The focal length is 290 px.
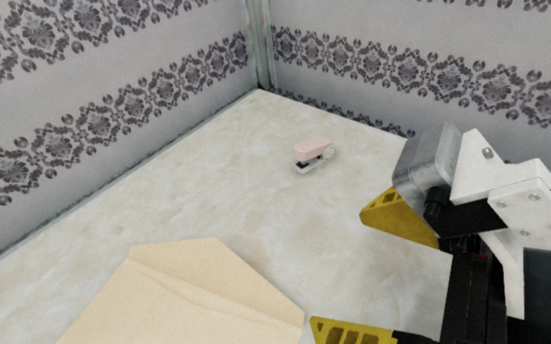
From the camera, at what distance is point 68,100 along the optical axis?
39.3 cm

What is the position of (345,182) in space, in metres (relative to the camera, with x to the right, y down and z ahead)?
(0.096, 0.015, 0.396)

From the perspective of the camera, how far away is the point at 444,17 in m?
0.381

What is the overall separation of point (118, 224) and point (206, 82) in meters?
0.303

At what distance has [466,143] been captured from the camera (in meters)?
0.133

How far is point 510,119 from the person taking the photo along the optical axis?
400mm

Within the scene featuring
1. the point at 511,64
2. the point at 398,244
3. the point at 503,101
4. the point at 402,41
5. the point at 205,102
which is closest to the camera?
the point at 398,244

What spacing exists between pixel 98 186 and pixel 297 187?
322mm

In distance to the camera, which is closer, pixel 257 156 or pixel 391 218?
pixel 391 218

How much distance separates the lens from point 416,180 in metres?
0.126

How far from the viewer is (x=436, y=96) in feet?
1.469

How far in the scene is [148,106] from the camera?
0.483 m

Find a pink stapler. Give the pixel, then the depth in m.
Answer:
[304,156], 0.389 m

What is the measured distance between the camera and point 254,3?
0.510 meters

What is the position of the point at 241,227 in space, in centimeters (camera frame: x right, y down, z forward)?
(-4.2, 6.9, 36.1)

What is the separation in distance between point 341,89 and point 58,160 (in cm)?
47.7

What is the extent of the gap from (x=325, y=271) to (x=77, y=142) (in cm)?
38.8

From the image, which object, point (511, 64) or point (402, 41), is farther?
point (402, 41)
